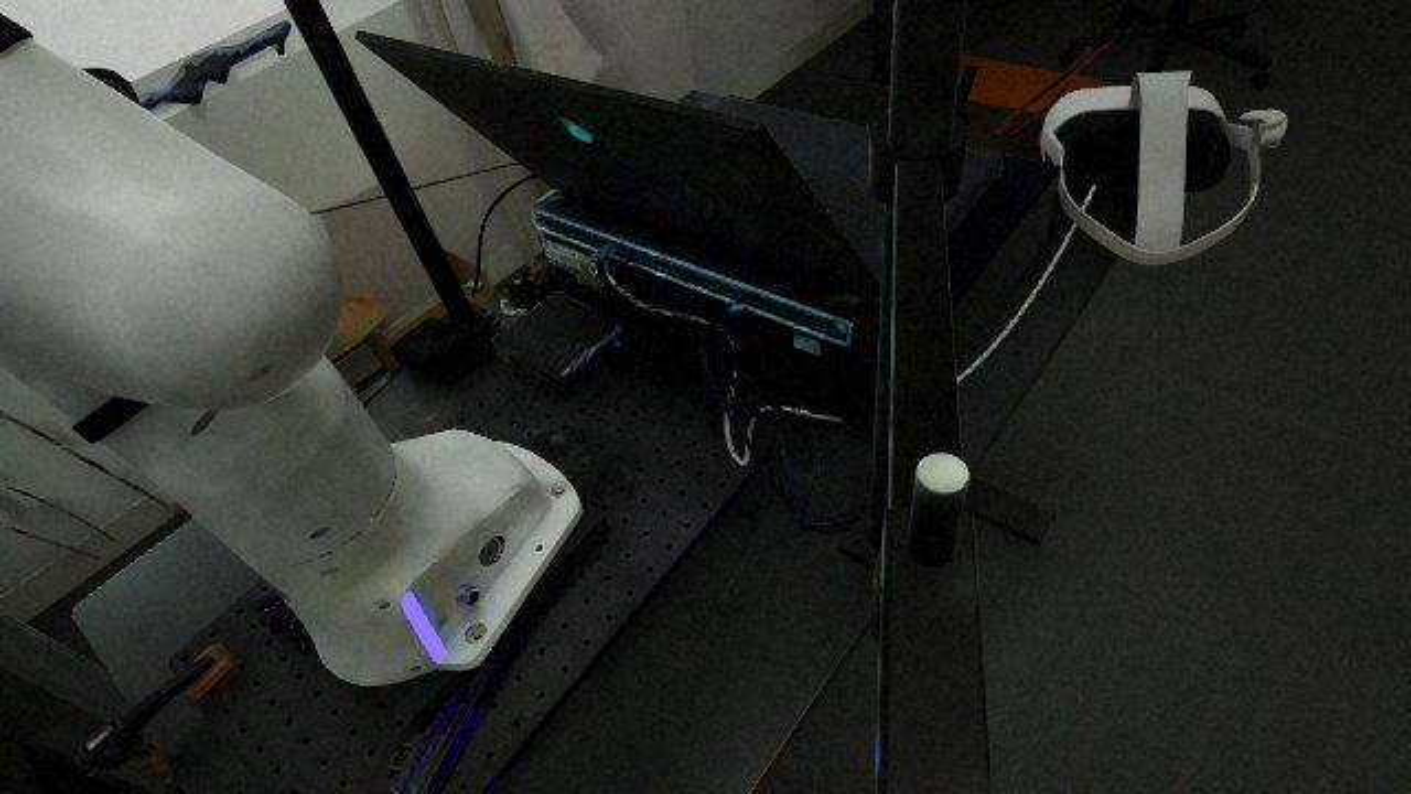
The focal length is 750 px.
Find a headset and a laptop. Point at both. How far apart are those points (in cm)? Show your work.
Headset: pixel (1107, 142), depth ~ 87.9 cm
Laptop: pixel (746, 234), depth ~ 64.1 cm
Difference in the image plane ~ 46.5 cm
Depth difference = 87.9 - 64.1 = 23.8 cm
Straight-line distance = sqrt(difference in the image plane**2 + depth difference**2) = sqrt(46.5**2 + 23.8**2) = 52.2 cm
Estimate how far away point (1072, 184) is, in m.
0.899
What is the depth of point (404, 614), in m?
0.497
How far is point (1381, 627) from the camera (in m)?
1.243
